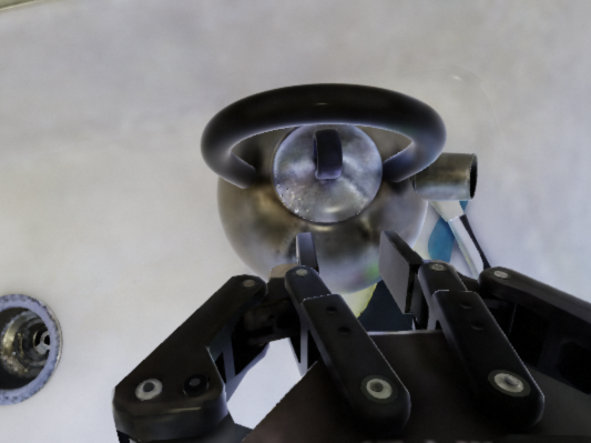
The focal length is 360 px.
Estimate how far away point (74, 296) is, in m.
0.383
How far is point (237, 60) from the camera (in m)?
0.335
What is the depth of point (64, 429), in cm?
35.9
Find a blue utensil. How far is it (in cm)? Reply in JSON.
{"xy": [438, 251], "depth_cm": 35.9}
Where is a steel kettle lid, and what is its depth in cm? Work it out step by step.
Location: (312, 160)
Edge pixels: (272, 173), (382, 173)
Size in pixels = 382 - 272 = 110 px
Real size ≈ 7.5 cm
Depth = focal length × real size / size in pixels = 360 × 7.5 / 110 = 24.5 cm
